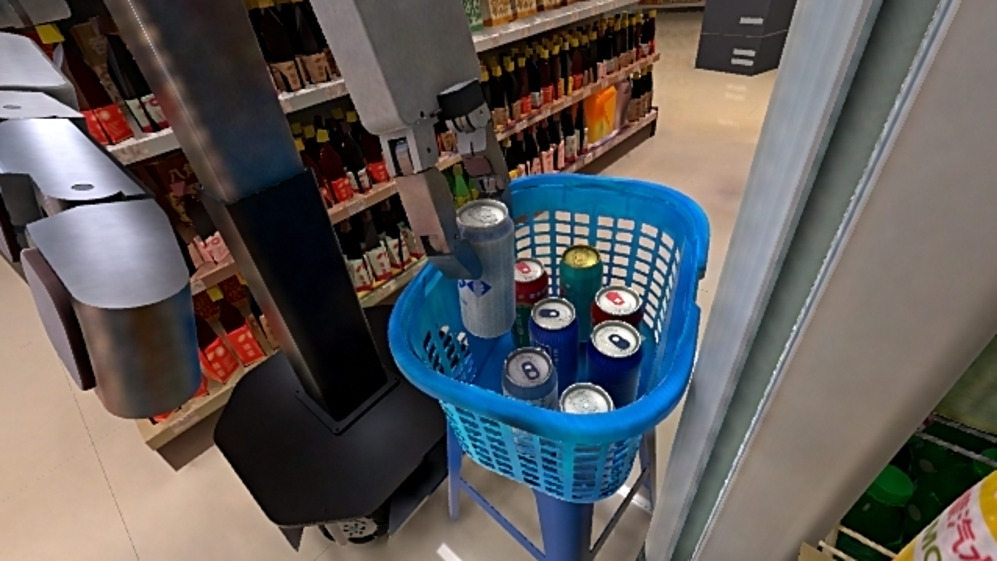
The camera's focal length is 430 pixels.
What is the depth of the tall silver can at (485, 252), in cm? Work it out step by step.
Actual span ≈ 16.0 cm
Endpoints: (484, 200), (488, 337)
Apparent span = √((488 − 484)² + (337 − 200)²) = 137 px
Distance = focal length × actual span ÷ apparent span = 430 × 16.0 ÷ 137 = 50.2 cm
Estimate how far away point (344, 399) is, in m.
0.879
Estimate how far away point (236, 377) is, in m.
1.174
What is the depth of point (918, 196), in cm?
17.1
